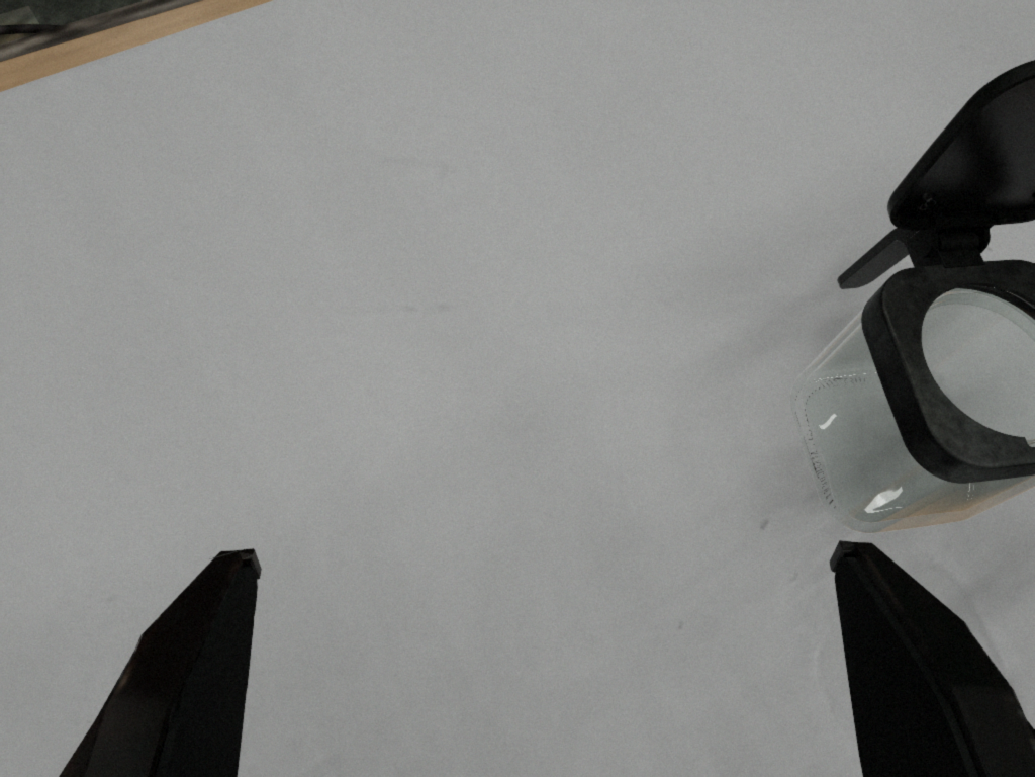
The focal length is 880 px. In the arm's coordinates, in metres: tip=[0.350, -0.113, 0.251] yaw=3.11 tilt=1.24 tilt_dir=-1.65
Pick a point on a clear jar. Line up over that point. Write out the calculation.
Clear jar: pixel (917, 396)
Where the gripper would land: (458, 695)
Error right in the image ≈ 0.138 m
Error up in the image ≈ 0.084 m
Image right, in the arm's axes = (cos(yaw), sin(yaw)) = (cos(3.11), sin(3.11)) = (-1.000, 0.032)
Image up, in the arm's axes = (-sin(yaw), cos(yaw)) = (-0.032, -1.000)
Move = error right × image right + error up × image up = 0.138 × (-1.000, 0.032) + 0.084 × (-0.032, -1.000) = (-0.141, -0.080) m
Target = tip + move = (0.350, -0.113) + (-0.141, -0.080) = (0.209, -0.193) m
Length of the move = √((-0.141)² + (-0.080)²) = 0.162 m
Lined up before the move (within 0.02 m)? 0.162 ≥ 0.02, so no
